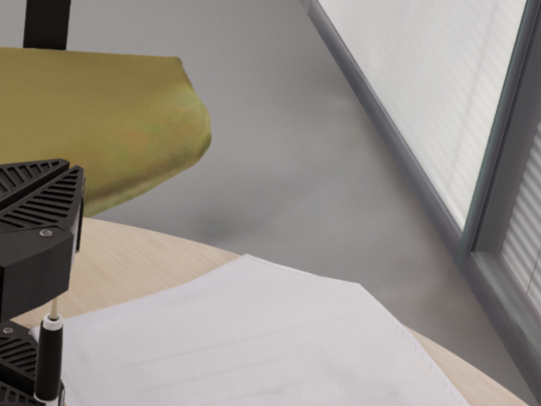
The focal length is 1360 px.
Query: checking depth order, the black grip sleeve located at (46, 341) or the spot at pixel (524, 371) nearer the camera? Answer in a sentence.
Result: Of the black grip sleeve located at (46, 341) and the spot at pixel (524, 371), the lower depth value goes to the black grip sleeve located at (46, 341).
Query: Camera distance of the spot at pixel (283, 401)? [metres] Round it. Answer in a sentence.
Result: The spot at pixel (283, 401) has a depth from the camera of 0.9 m.
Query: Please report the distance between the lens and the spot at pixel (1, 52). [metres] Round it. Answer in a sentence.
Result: From the lens, the spot at pixel (1, 52) is about 1.9 m away.
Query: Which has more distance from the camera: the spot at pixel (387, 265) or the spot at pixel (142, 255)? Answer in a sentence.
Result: Out of the spot at pixel (142, 255) and the spot at pixel (387, 265), the one further from the camera is the spot at pixel (387, 265).
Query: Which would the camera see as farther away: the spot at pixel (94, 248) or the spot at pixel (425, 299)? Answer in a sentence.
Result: Out of the spot at pixel (94, 248) and the spot at pixel (425, 299), the one further from the camera is the spot at pixel (425, 299).
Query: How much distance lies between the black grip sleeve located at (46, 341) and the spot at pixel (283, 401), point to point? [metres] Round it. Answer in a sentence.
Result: The straight-line distance between the black grip sleeve located at (46, 341) and the spot at pixel (283, 401) is 0.3 m.
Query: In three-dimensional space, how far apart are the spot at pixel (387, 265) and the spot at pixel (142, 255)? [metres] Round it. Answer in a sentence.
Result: The distance separating the spot at pixel (387, 265) and the spot at pixel (142, 255) is roughly 1.5 m.
